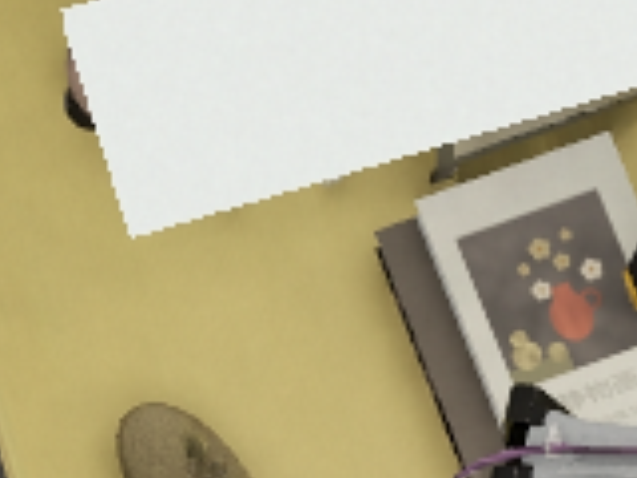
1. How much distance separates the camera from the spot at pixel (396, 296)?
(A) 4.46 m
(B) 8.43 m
(A)
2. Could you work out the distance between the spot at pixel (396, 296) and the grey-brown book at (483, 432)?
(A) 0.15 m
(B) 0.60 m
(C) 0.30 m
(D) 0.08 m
(A)
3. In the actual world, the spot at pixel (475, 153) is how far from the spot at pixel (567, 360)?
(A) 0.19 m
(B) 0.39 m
(A)
